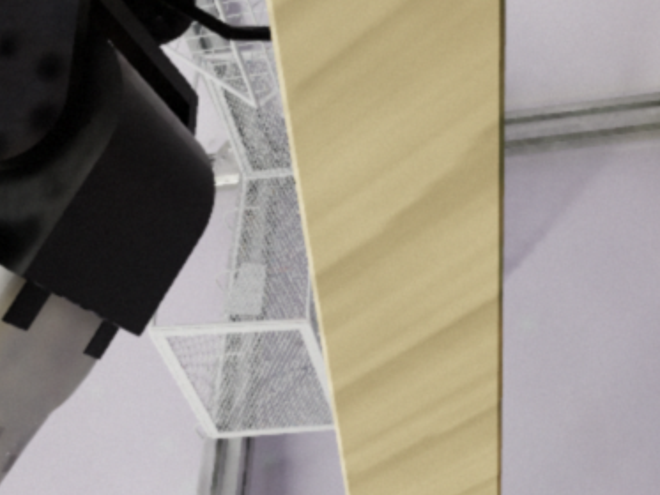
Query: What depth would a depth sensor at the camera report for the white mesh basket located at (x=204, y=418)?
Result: approximately 674 millimetres
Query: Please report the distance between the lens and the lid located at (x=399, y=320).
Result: approximately 36 millimetres
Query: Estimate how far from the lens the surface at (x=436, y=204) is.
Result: approximately 32 millimetres
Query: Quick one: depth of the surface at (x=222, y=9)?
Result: approximately 566 millimetres
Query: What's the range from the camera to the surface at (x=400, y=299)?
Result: approximately 35 millimetres
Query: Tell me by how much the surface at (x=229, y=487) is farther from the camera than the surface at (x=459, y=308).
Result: approximately 636 millimetres
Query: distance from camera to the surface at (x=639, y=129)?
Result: approximately 820 millimetres
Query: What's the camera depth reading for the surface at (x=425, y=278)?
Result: approximately 34 millimetres
